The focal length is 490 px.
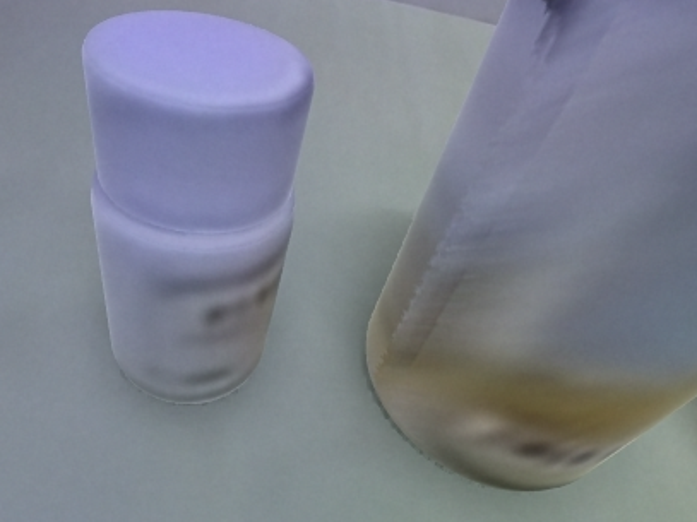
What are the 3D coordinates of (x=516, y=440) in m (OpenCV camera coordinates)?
(0.027, 0.030, 0.084)

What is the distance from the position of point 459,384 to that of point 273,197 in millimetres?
44

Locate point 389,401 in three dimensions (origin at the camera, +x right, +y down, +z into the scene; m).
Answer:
(0.007, 0.028, 0.098)

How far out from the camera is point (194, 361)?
7.9 centimetres

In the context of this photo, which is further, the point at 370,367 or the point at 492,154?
the point at 370,367

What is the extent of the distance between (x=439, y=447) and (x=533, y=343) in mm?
33

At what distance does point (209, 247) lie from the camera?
0.208 feet

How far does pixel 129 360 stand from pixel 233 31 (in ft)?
0.186

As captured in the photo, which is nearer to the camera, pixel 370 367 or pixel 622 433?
pixel 622 433

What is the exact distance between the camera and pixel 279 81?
2.32 inches

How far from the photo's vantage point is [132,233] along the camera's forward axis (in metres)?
0.062

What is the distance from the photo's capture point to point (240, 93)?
54 mm

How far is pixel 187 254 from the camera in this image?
2.46 inches

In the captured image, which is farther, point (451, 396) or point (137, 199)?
point (451, 396)

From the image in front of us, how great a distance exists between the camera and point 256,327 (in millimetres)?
83

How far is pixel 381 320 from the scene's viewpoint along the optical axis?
101mm

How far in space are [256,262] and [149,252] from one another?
15 mm
